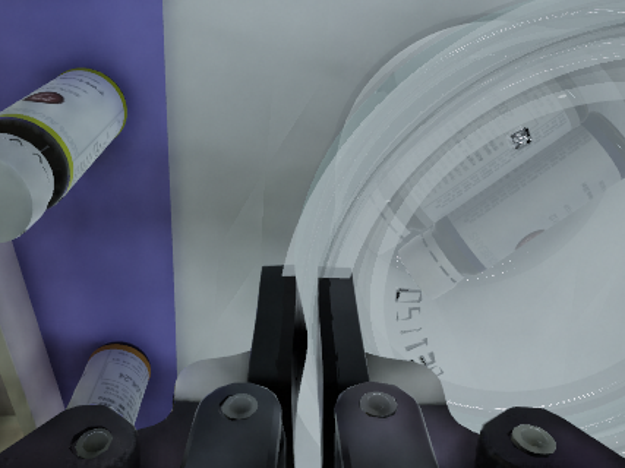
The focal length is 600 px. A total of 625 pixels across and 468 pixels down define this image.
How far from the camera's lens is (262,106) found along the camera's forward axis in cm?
19.6

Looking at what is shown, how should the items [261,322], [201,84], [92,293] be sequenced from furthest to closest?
1. [92,293]
2. [201,84]
3. [261,322]

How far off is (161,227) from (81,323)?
0.179 ft

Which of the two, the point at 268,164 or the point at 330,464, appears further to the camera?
the point at 268,164

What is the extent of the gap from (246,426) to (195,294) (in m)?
0.155

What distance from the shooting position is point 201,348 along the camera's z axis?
240mm

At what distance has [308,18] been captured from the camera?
0.184 m

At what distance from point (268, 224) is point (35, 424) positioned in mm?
113

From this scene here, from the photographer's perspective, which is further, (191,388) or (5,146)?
(5,146)

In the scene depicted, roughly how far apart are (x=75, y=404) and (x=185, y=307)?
2.03 inches

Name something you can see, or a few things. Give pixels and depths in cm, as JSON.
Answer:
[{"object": "yellow banded white vial", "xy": [98, 111], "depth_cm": 16.6}]

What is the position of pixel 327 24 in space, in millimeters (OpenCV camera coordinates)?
(4, -65, 185)

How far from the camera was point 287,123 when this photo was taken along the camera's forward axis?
19.9cm

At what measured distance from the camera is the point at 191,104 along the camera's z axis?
0.641ft

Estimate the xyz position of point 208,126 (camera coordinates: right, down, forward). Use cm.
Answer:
(-3.5, -3.6, 19.9)

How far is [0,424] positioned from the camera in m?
0.245

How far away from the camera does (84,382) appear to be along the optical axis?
21.4 centimetres

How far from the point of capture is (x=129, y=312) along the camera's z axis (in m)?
0.229
